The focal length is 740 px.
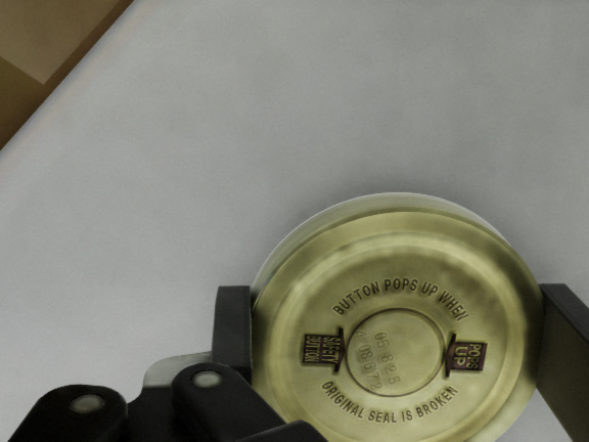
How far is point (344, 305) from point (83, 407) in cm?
6.2

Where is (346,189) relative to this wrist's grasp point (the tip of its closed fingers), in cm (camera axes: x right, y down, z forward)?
(-0.8, -2.9, 1.3)

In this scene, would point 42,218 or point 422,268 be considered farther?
point 42,218

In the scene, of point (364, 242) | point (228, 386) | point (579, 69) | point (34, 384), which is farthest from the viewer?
point (34, 384)

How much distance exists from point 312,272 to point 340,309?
0.42 inches

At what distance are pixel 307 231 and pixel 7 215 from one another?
8.2 cm

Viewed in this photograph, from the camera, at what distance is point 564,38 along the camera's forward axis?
0.174m

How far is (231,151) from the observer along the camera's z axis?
0.181 m

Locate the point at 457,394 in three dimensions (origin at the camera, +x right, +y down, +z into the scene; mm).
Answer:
(36, 38, 164)

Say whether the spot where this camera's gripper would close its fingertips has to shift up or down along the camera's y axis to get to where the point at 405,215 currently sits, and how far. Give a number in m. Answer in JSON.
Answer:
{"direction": "up", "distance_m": 0.022}

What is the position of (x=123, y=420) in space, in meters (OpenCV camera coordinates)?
(-0.026, 0.030, 0.111)

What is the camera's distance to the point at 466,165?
0.184 meters

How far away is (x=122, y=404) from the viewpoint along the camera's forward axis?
112 millimetres

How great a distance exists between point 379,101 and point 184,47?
0.048 m

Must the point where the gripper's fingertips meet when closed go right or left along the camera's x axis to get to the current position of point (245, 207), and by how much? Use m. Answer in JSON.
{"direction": "left", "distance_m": 0.033}

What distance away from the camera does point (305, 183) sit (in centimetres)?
18.5

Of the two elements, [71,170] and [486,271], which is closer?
[486,271]

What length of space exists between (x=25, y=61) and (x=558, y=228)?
0.154 meters

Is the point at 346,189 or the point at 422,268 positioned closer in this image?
the point at 422,268

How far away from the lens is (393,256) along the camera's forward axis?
0.153 meters

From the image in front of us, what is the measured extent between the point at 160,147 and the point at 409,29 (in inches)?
2.58

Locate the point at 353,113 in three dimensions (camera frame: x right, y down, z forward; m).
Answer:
(0.014, -0.026, 0.179)

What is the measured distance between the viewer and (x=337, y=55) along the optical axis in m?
0.174

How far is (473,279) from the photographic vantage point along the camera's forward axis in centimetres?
15.6

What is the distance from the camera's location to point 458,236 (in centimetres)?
15.1

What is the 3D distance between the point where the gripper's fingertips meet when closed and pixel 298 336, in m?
0.025

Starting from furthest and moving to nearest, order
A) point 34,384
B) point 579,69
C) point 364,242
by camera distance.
point 34,384
point 579,69
point 364,242
